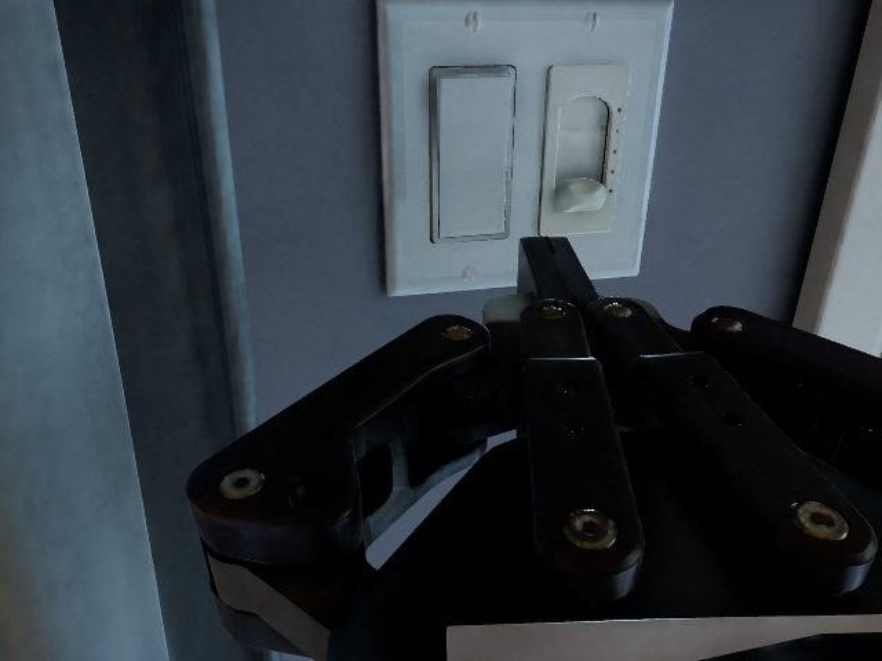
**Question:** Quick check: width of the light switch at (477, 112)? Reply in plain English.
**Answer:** I'd estimate 0.028 m.

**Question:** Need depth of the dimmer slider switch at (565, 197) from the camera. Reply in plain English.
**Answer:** 0.271 m, roughly.

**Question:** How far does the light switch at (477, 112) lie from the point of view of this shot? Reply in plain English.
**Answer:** Close to 0.252 m.

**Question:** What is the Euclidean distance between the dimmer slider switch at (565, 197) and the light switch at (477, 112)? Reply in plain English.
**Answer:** My estimate is 0.050 m.

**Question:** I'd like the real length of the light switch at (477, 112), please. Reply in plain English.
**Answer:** Probably 0.062 m.

